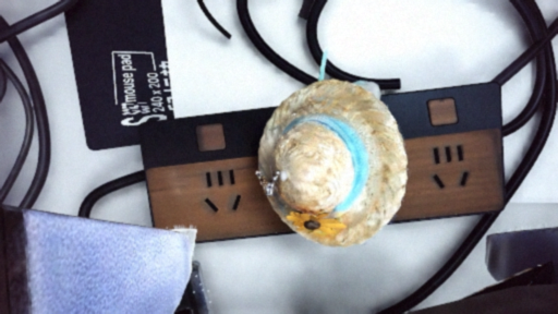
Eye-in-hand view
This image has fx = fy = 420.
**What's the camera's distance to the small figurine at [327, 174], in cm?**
16.6 centimeters

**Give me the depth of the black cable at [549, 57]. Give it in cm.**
25.4 centimeters

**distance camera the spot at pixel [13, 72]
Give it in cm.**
27.1 centimeters

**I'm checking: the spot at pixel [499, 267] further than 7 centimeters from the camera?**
Yes

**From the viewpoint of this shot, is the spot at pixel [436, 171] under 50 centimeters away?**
Yes

